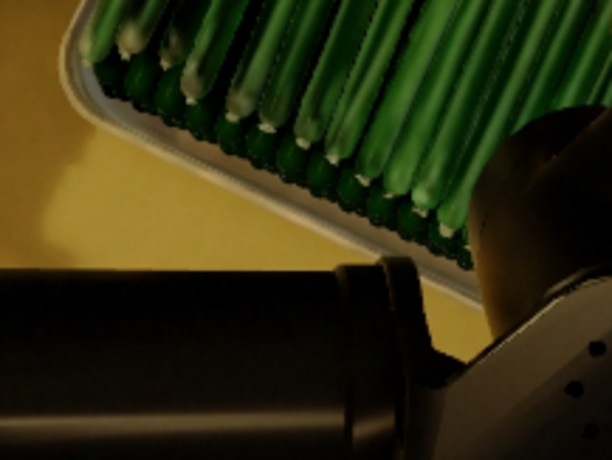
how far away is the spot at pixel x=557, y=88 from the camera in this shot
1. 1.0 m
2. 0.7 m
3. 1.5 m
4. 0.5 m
3. 1.5 m
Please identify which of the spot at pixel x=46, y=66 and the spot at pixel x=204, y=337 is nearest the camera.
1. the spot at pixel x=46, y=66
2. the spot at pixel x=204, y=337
2. the spot at pixel x=204, y=337
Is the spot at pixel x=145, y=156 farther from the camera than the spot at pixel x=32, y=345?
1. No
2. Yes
2. Yes
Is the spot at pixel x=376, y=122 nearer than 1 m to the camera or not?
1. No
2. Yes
1. No
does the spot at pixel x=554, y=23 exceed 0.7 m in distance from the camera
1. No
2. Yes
2. Yes
